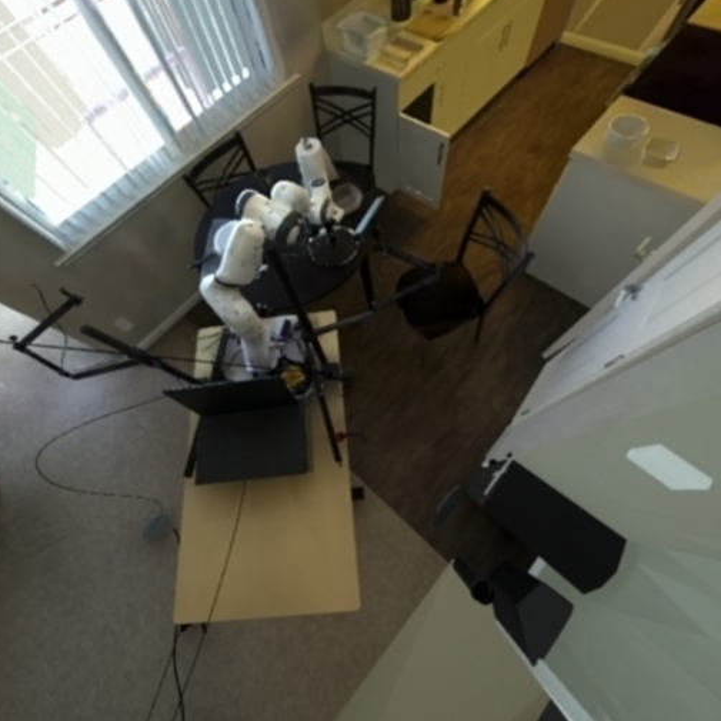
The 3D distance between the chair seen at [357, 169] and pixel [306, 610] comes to 261cm.
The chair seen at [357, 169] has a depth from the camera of 238cm.
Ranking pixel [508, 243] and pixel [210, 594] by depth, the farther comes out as pixel [508, 243].
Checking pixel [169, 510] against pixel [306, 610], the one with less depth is pixel [306, 610].
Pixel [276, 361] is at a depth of 143cm.
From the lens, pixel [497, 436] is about 203cm away.
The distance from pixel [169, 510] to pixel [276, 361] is 144cm.
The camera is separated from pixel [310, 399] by 139cm.
